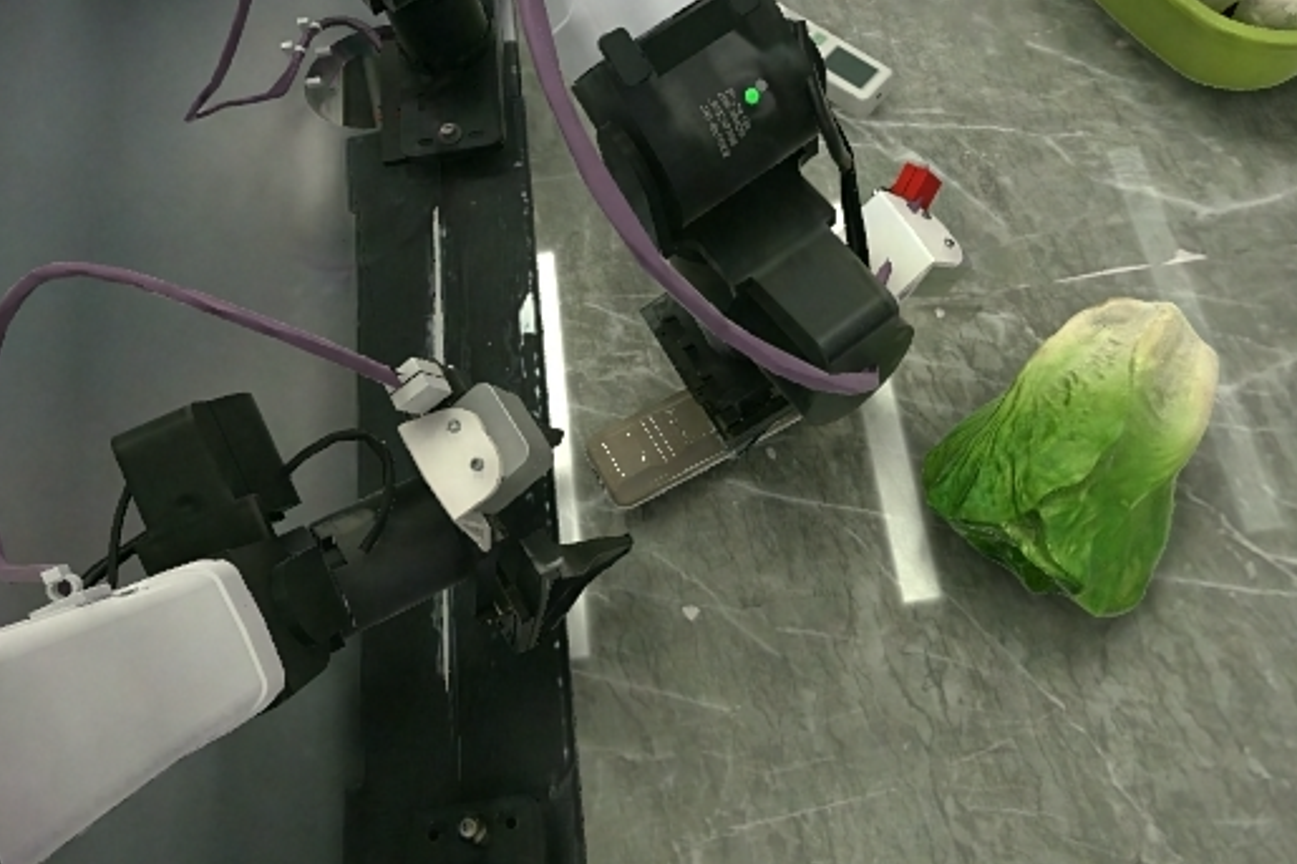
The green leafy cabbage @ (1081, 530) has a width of 4.5 inches.
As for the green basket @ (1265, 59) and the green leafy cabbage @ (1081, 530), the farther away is the green basket.
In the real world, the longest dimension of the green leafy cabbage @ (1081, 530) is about 6.3 inches.
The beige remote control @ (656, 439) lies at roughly 23.1 inches from the camera.
